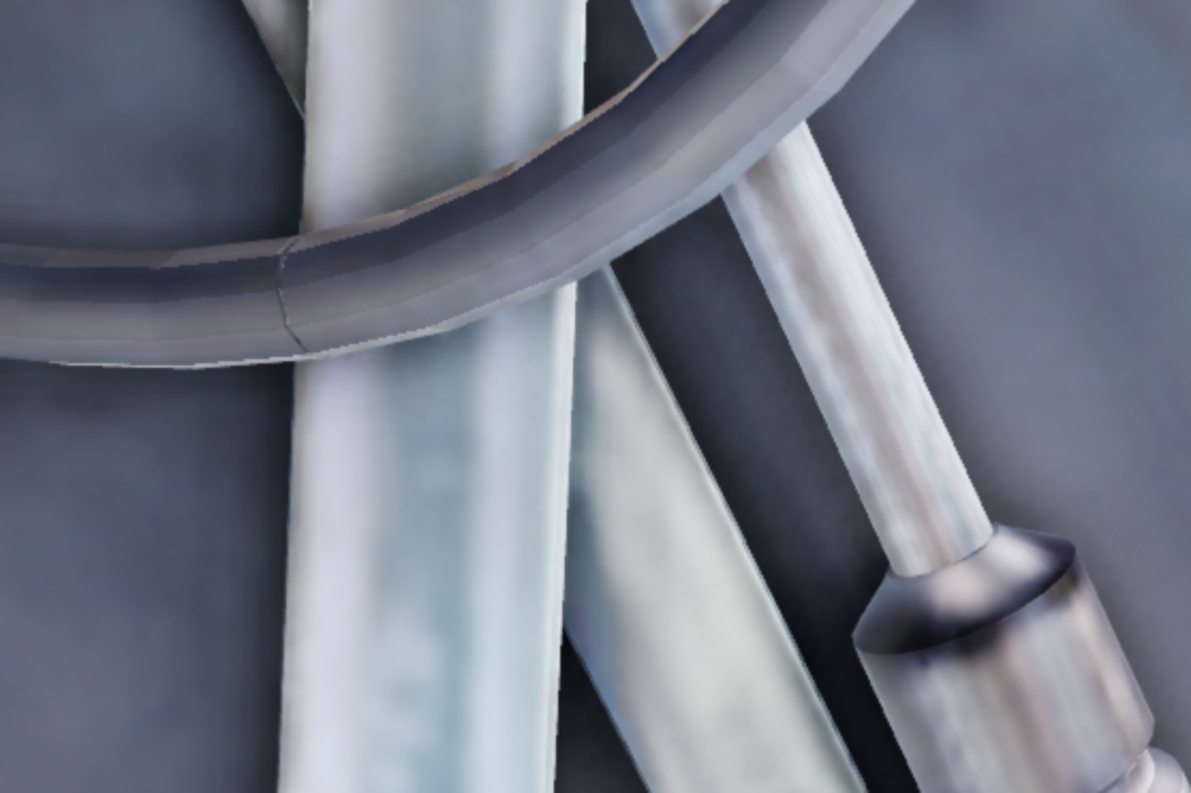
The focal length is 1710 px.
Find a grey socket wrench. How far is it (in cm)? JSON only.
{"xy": [982, 674], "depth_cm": 10.3}
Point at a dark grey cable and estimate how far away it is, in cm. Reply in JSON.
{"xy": [552, 221], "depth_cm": 8.4}
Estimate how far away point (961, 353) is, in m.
0.119
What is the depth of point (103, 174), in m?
0.114
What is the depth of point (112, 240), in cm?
11.4
